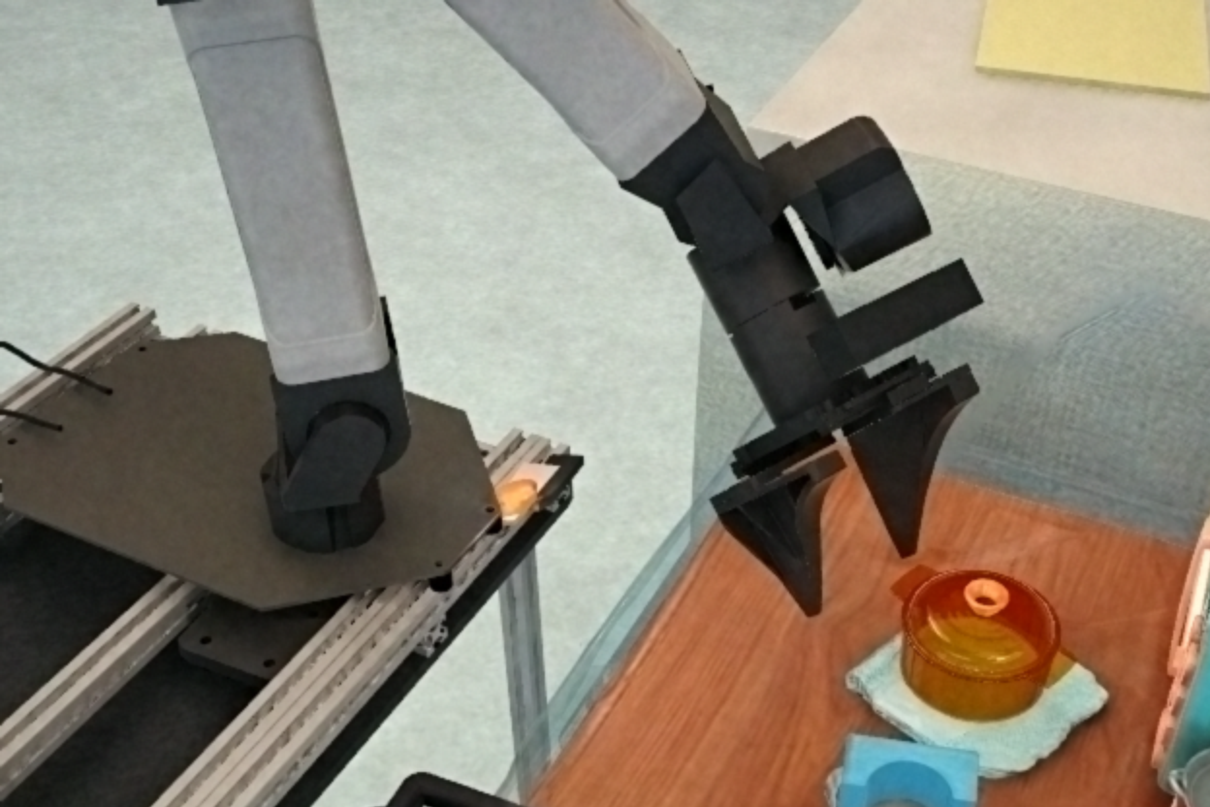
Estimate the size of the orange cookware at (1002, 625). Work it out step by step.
Physical size ≈ 8.8 cm
Edges: (902, 625), (1060, 625)
Size in the image = 1060 − 902 = 158 px
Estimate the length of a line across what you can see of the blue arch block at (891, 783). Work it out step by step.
Physical size ≈ 6.3 cm
Edges: (841, 776), (977, 795)
Size in the image = √((977 − 841)² + (795 − 776)²) = 137 px
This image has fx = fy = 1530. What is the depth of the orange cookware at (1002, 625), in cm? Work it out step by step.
Depth = focal length × physical size / size in the image = 1530 × 8.8 / 158 = 85.2 cm
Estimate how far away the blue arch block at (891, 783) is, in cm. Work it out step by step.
Depth = focal length × physical size / size in the image = 1530 × 6.3 / 137 = 70.4 cm
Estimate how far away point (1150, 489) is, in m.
1.054
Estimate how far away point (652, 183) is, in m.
0.732
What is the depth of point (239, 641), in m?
0.815
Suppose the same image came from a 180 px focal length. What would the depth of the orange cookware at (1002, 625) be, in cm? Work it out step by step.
Depth = focal length × physical size / size in the image = 180 × 8.8 / 158 = 10.0 cm
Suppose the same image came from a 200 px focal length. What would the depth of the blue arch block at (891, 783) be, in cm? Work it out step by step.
Depth = focal length × physical size / size in the image = 200 × 6.3 / 137 = 9.2 cm
